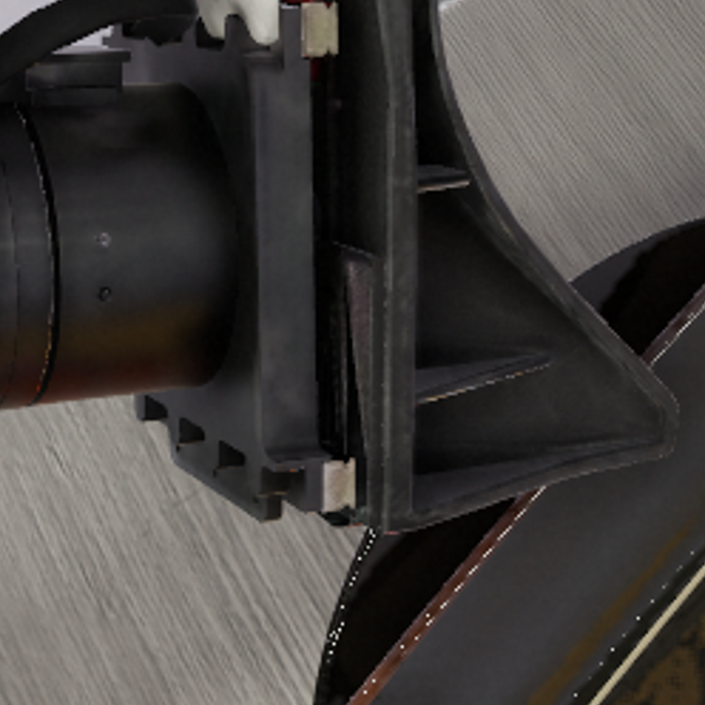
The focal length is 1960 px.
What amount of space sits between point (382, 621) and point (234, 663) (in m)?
0.224

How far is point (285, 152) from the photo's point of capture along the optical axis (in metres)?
0.332

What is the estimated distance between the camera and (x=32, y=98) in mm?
338

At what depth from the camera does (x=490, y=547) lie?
43.0cm

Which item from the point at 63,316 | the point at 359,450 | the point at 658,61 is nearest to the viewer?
the point at 63,316

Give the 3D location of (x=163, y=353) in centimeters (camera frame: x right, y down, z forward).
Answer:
(-3.3, 0.0, 34.5)

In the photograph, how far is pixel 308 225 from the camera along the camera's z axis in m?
0.336

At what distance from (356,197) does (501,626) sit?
124mm

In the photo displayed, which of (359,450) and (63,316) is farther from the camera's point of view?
(359,450)

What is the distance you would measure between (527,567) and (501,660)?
21 mm

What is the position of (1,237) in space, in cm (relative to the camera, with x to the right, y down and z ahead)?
(-5.8, -1.9, 32.3)

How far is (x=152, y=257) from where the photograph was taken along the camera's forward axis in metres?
0.334

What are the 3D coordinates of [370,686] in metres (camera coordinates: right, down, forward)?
(0.004, 0.072, 0.425)

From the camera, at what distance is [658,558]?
44.6 cm

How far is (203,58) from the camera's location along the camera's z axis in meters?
0.347

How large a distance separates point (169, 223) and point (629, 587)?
162 mm

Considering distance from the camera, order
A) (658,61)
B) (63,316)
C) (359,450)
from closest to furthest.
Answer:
(63,316) < (359,450) < (658,61)

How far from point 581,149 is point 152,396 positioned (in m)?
0.358

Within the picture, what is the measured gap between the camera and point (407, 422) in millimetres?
351

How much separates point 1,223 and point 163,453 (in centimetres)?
38.5

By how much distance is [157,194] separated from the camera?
0.335 metres

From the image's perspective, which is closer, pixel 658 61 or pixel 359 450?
pixel 359 450
